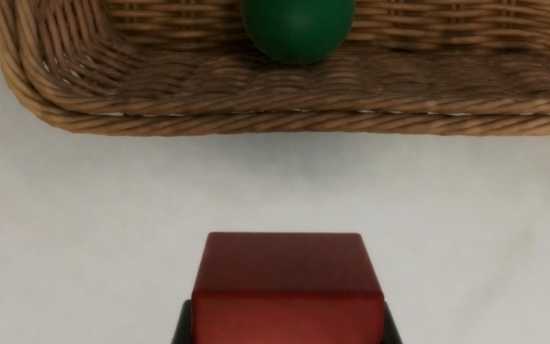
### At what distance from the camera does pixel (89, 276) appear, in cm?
32.9 cm.

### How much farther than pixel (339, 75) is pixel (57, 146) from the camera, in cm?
4.5 cm.

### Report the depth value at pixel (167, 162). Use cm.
31.6 cm.

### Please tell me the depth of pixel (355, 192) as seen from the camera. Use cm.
31.9 cm.

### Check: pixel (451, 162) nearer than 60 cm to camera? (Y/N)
Y.

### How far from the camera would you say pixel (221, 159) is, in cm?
31.5 cm.

